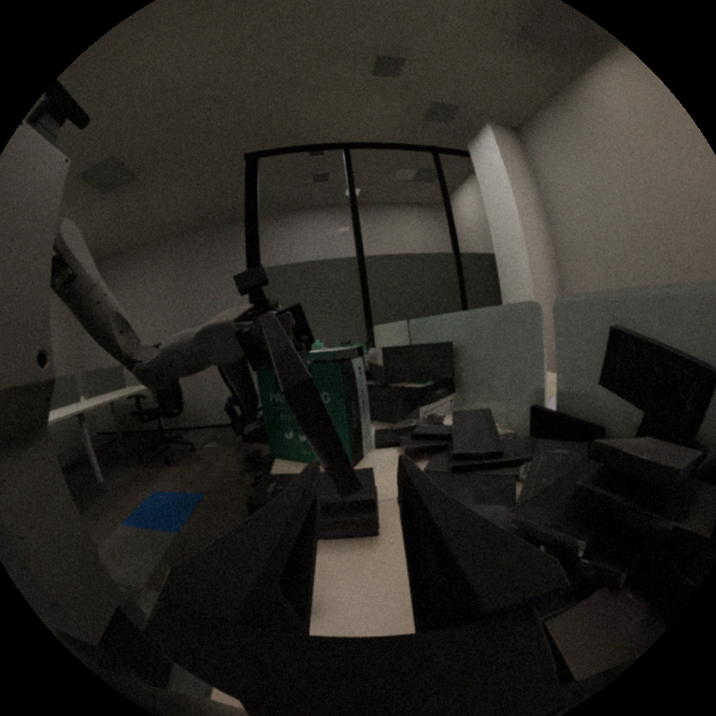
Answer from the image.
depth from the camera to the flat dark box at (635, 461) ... 5 in.
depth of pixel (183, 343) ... 20 in.
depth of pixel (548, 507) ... 8 in.
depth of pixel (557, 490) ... 9 in.
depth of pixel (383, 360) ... 33 in.
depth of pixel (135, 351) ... 23 in.
